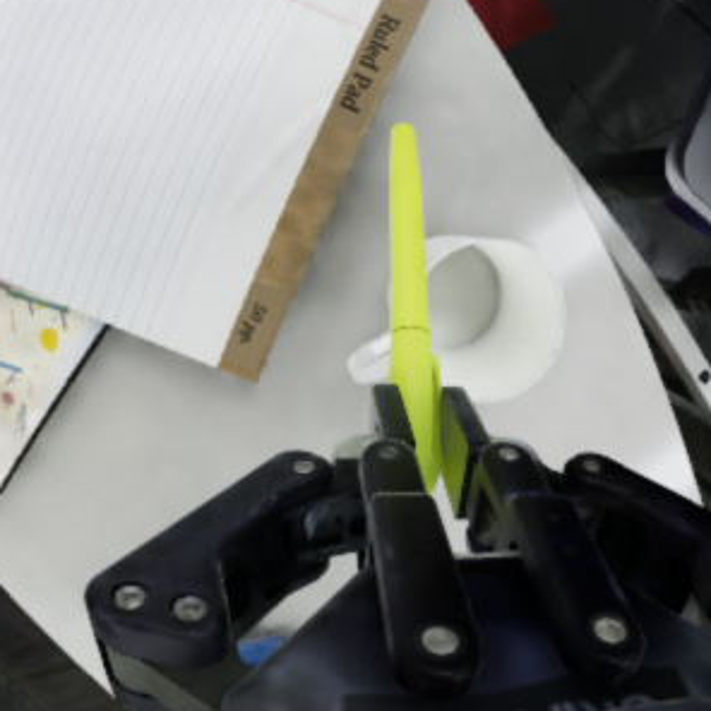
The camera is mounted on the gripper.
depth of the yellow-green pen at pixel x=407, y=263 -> 18.2 centimetres.
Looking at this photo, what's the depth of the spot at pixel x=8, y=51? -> 23.8 centimetres.
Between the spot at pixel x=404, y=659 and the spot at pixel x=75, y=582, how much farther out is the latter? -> 28.5 centimetres.
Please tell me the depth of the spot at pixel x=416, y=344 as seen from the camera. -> 17.1 centimetres.
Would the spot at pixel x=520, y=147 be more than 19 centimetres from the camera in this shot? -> Yes.
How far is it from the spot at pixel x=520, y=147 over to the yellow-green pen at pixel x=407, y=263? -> 17.2 centimetres.
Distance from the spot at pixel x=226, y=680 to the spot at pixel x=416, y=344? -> 11.3 centimetres.
